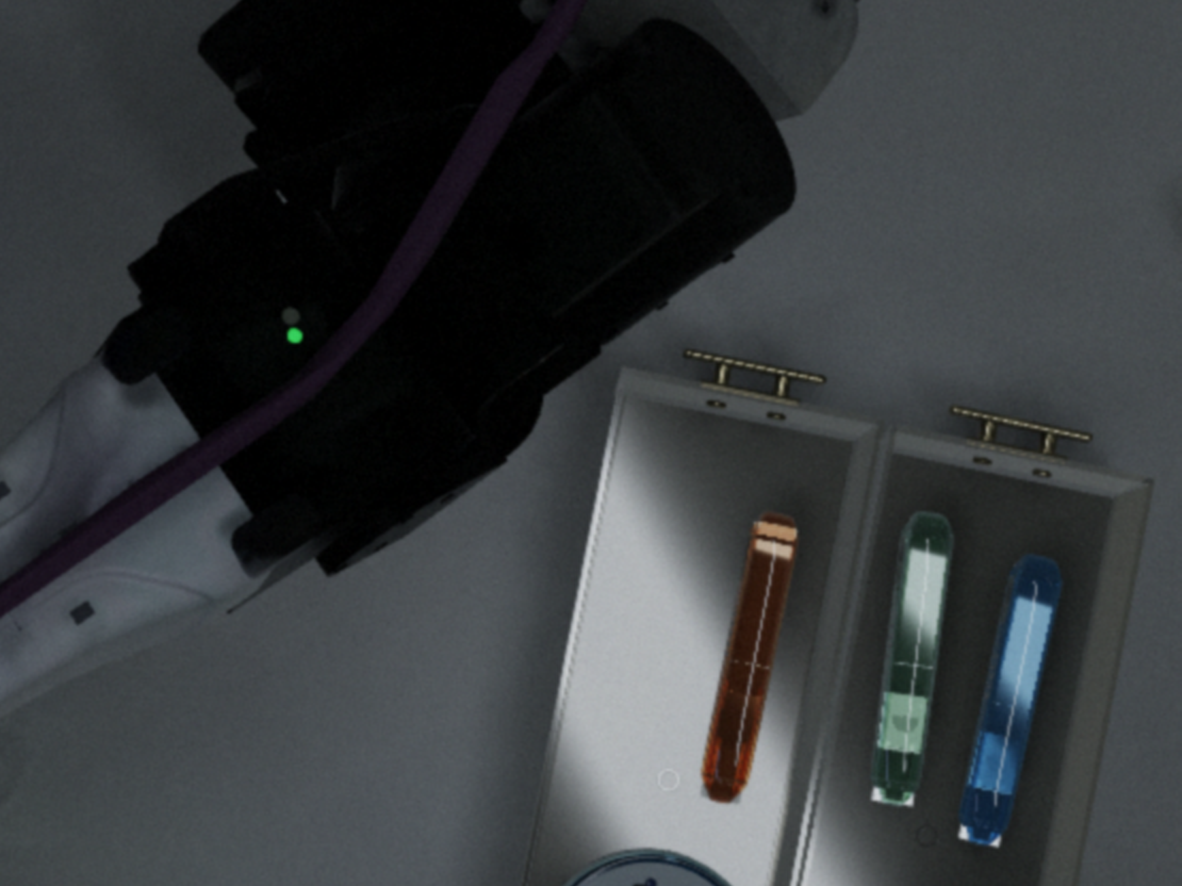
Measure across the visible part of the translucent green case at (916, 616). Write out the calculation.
Real span ≈ 8.0 cm
Endpoints: (895, 781), (930, 513)
Span in the image = √((930 - 895)² + (781 - 513)²) = 270 px
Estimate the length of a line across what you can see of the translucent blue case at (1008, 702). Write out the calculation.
Real span ≈ 8.0 cm
Endpoints: (983, 820), (1040, 556)
Span in the image = √((1040 - 983)² + (820 - 556)²) = 270 px
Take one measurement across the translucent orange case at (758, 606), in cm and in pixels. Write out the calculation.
Real span ≈ 8.1 cm
Endpoints: (723, 779), (778, 513)
Span in the image = √((778 - 723)² + (779 - 513)²) = 272 px
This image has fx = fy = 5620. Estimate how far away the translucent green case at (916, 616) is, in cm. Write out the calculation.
Depth = focal length · real span / span in the image = 5620 · 8.0 / 270 = 166.5 cm
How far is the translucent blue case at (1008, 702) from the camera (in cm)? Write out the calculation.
Depth = focal length · real span / span in the image = 5620 · 8.0 / 270 = 166.5 cm
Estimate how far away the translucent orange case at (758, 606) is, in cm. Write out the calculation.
Depth = focal length · real span / span in the image = 5620 · 8.1 / 272 = 167.4 cm
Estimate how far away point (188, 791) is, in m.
1.697
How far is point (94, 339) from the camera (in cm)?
171.4
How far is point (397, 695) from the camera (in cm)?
170.0
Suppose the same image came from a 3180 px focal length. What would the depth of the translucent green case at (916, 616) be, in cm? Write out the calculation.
Depth = focal length · real span / span in the image = 3180 · 8.0 / 270 = 94.2 cm
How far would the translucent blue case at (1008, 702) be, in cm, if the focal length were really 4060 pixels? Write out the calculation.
Depth = focal length · real span / span in the image = 4060 · 8.0 / 270 = 120.3 cm
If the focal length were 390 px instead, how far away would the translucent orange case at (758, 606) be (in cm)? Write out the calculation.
Depth = focal length · real span / span in the image = 390 · 8.1 / 272 = 11.6 cm
